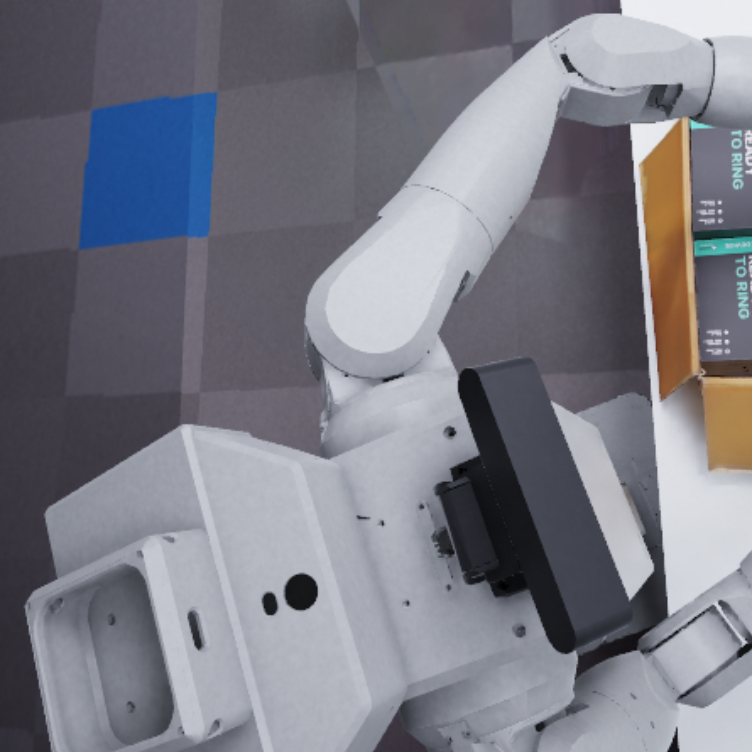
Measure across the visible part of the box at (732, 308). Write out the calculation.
Real size ≈ 20.0 cm
Edge pixels: (729, 238), (735, 362)
Size in the image = √((735 - 729)² + (362 - 238)²) = 124 px
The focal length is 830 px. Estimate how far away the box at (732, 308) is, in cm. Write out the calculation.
Depth = focal length · real size / size in the image = 830 · 20.0 / 124 = 133.9 cm
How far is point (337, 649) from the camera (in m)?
0.54
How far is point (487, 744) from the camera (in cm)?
62.8
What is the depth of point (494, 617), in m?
0.59
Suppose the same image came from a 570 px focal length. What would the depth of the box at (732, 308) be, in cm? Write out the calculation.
Depth = focal length · real size / size in the image = 570 · 20.0 / 124 = 91.9 cm
